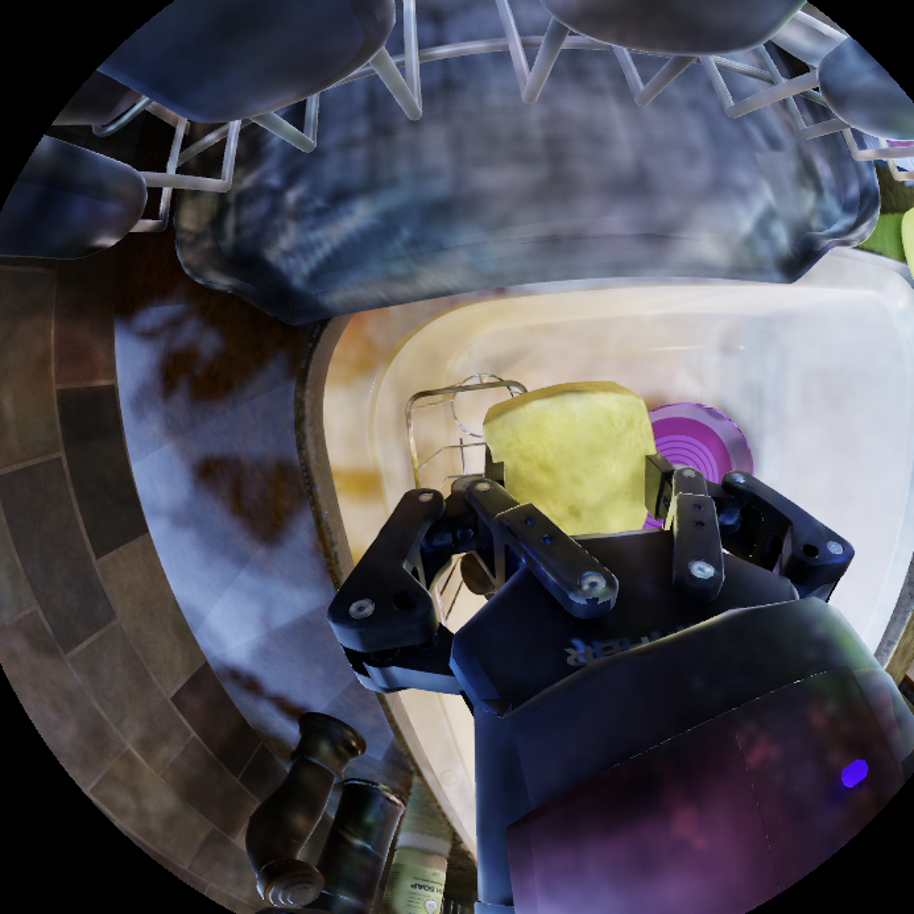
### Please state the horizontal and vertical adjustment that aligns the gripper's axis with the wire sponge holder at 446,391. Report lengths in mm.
You'd move 58 mm to the left and 19 mm up.

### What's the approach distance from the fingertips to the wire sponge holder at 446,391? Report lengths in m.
0.046 m along the approach axis.

